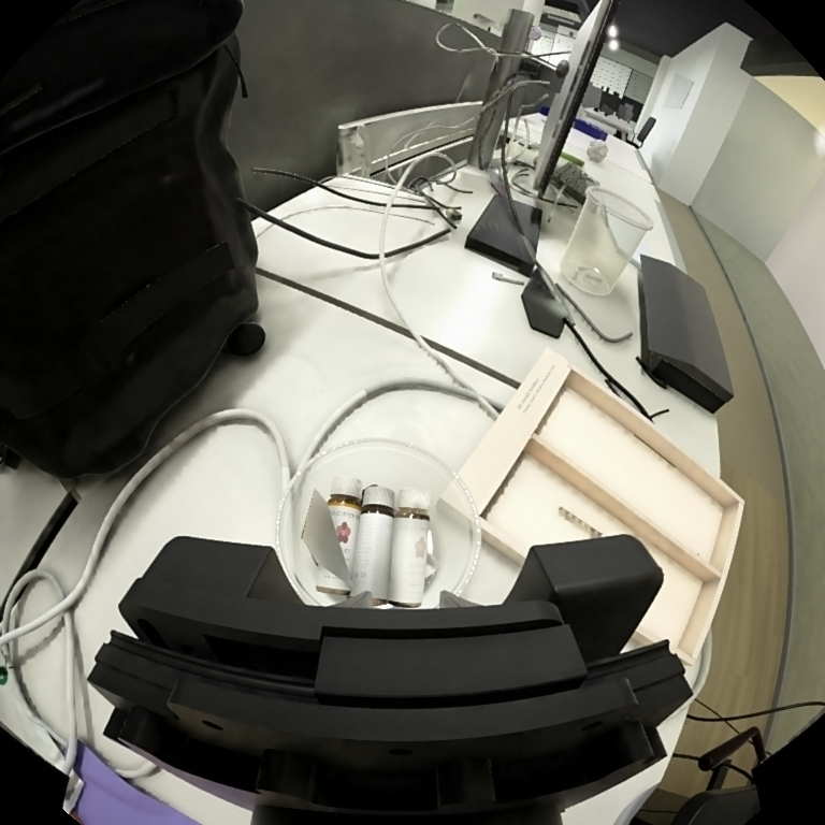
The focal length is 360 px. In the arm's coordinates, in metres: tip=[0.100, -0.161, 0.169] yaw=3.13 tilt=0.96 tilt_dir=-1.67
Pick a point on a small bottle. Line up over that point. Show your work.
Small bottle: at (410, 546)
Spot straight below the gripper: (393, 605)
Error right in the image ~ 0.010 m
Error up in the image ~ 0.037 m
Image right, in the arm's axes = (cos(yaw), sin(yaw)) = (cos(3.13), sin(3.13)) = (-1.000, 0.012)
Image up, in the arm's axes = (-sin(yaw), cos(yaw)) = (-0.012, -1.000)
Move = error right * image right + error up * image up = 0.010 * (-1.000, 0.012) + 0.037 * (-0.012, -1.000) = (-0.010, -0.037) m
Goal = tip + move = (0.100, -0.161) + (-0.010, -0.037) = (0.090, -0.198) m
Distance to move = sqrt((-0.010)**2 + (-0.037)**2) = 0.038 m
Already lined up (within 0.02 m)? 0.038 >= 0.02, so no
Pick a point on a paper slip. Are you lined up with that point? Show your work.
Paper slip: at (321, 544)
Spot straight below the gripper: (393, 605)
Error right in the image ~ -0.045 m
Error up in the image ~ 0.035 m
Image right, in the arm's axes = (cos(yaw), sin(yaw)) = (cos(3.13), sin(3.13)) = (-1.000, 0.012)
Image up, in the arm's axes = (-sin(yaw), cos(yaw)) = (-0.012, -1.000)
Move = error right * image right + error up * image up = -0.045 * (-1.000, 0.012) + 0.035 * (-0.012, -1.000) = (0.045, -0.036) m
Goal = tip + move = (0.100, -0.161) + (0.045, -0.036) = (0.145, -0.197) m
Distance to move = sqrt(0.045**2 + (-0.036)**2) = 0.058 m
Lined up (within 0.02 m)? 0.058 >= 0.02, so no
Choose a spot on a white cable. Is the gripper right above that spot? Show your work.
White cable: at (217, 418)
Spot straight below the gripper: (393, 605)
Error right in the image ~ -0.156 m
Error up in the image ~ 0.144 m
Image right, in the arm's axes = (cos(yaw), sin(yaw)) = (cos(3.13), sin(3.13)) = (-1.000, 0.012)
Image up, in the arm's axes = (-sin(yaw), cos(yaw)) = (-0.012, -1.000)
Move = error right * image right + error up * image up = -0.156 * (-1.000, 0.012) + 0.144 * (-0.012, -1.000) = (0.154, -0.146) m
Goal = tip + move = (0.100, -0.161) + (0.154, -0.146) = (0.254, -0.307) m
Distance to move = sqrt(0.154**2 + (-0.146)**2) = 0.212 m
Lined up (within 0.02 m)? 0.212 >= 0.02, so no
